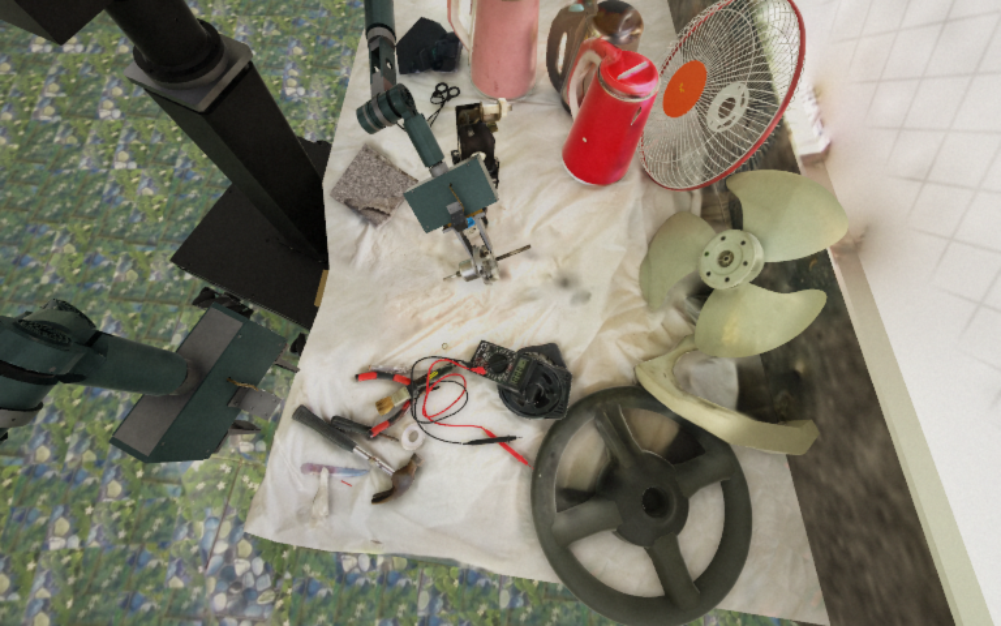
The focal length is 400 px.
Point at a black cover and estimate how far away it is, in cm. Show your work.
Position in the image: (545, 381)
Endpoints: (523, 417), (548, 363)
Size in pixels = sqrt((548 - 523)**2 + (417 - 363)**2) = 60 px
True size ~ 11.2 cm
Distance = focal length * true size / size in pixels = 400 * 11.2 / 60 = 74.7 cm
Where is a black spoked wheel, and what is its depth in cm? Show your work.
Position in the image: (631, 489)
Endpoints: (539, 448), (738, 577)
Size in pixels = sqrt((738 - 539)**2 + (577 - 448)**2) = 237 px
True size ~ 39.7 cm
Distance = focal length * true size / size in pixels = 400 * 39.7 / 237 = 67.0 cm
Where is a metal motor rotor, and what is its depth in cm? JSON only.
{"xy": [492, 265], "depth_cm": 79.4}
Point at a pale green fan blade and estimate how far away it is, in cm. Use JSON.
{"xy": [735, 318], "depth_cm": 73.8}
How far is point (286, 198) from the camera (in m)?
0.932
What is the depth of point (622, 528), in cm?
68.3
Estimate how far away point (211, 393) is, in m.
0.393
